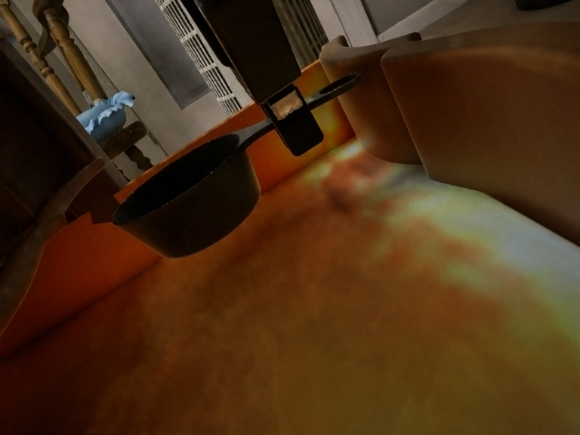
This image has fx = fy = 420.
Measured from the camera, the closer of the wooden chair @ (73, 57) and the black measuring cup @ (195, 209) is the black measuring cup.
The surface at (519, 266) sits 6.8 inches from the camera.
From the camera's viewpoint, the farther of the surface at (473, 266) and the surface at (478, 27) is the surface at (478, 27).
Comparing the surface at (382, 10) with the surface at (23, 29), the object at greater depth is the surface at (382, 10).
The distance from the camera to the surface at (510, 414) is 5.2 inches.
